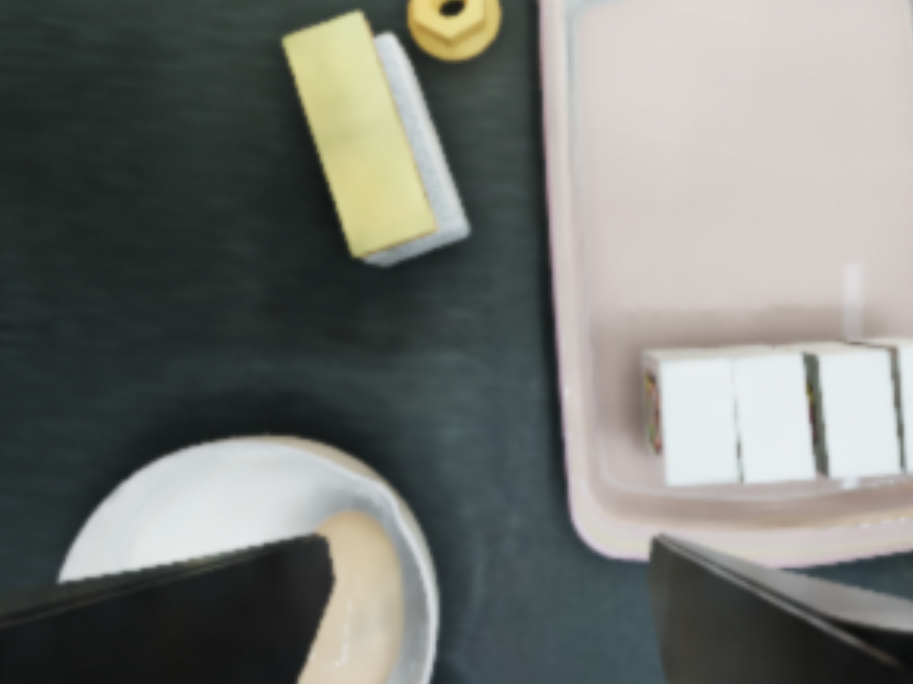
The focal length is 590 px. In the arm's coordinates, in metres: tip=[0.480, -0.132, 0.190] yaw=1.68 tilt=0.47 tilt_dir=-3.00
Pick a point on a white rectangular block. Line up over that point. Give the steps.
White rectangular block: pixel (691, 431)
Where the gripper would land: (523, 426)
Error right in the picture ≈ 0.052 m
Error up in the picture ≈ 0.006 m
Picture right, in the arm's axes = (cos(yaw), sin(yaw)) = (cos(1.68), sin(1.68)) = (-0.109, 0.994)
Picture up, in the arm's axes = (-sin(yaw), cos(yaw)) = (-0.994, -0.109)
Move = error right × picture right + error up × picture up = 0.052 × (-0.109, 0.994) + 0.006 × (-0.994, -0.109) = (-0.012, 0.051) m
Goal = tip + move = (0.480, -0.132) + (-0.012, 0.051) = (0.468, -0.081) m
Distance to move = √((-0.012)² + 0.051²) = 0.052 m
Lined up before the move (within 0.02 m)? 0.052 ≥ 0.02, so no
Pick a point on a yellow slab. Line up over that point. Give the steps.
Yellow slab: pixel (352, 73)
Where the gripper would land: (523, 426)
Error right in the picture ≈ -0.053 m
Error up in the picture ≈ 0.117 m
Picture right, in the arm's axes = (cos(yaw), sin(yaw)) = (cos(1.68), sin(1.68)) = (-0.109, 0.994)
Picture up, in the arm's axes = (-sin(yaw), cos(yaw)) = (-0.994, -0.109)
Move = error right × picture right + error up × picture up = -0.053 × (-0.109, 0.994) + 0.117 × (-0.994, -0.109) = (-0.111, -0.065) m
Goal = tip + move = (0.480, -0.132) + (-0.111, -0.065) = (0.369, -0.197) m
Distance to move = √((-0.111)² + (-0.065)²) = 0.129 m
Lined up before the move (within 0.02 m)? 0.129 ≥ 0.02, so no
